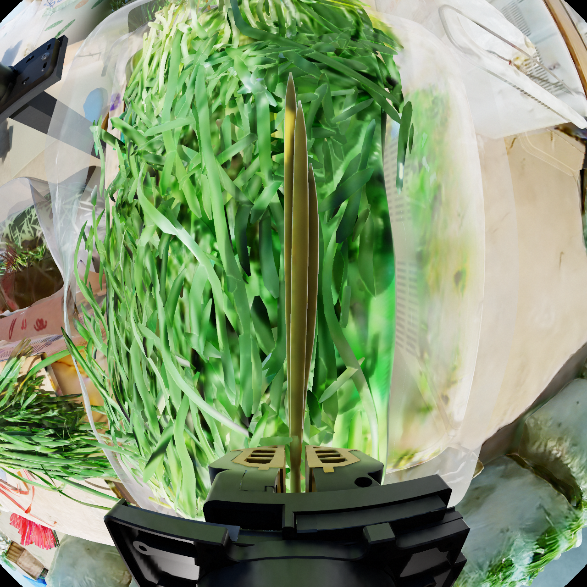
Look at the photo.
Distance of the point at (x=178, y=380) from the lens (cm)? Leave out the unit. 13.5
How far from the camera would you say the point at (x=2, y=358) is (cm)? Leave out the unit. 29.8
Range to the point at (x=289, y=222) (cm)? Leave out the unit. 13.2
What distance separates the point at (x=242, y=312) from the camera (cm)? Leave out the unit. 14.6
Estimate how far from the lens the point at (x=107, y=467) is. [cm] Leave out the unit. 25.4
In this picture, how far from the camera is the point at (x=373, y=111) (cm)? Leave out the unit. 17.2
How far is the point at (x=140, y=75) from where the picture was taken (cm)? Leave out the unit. 17.2
